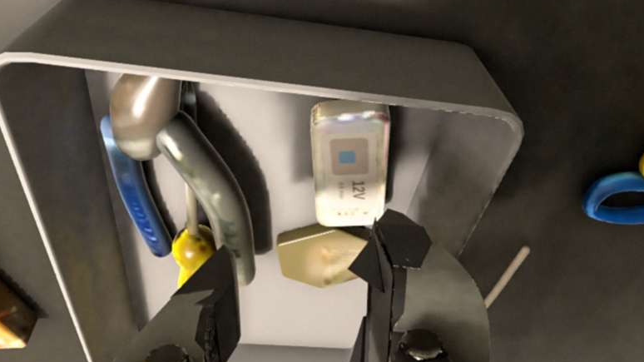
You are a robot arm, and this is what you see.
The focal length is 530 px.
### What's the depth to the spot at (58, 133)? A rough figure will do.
16 cm.

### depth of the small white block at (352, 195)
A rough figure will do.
19 cm.

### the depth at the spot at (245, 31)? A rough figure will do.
14 cm.

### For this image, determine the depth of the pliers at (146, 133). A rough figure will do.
16 cm.

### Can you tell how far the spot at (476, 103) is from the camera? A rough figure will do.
13 cm.

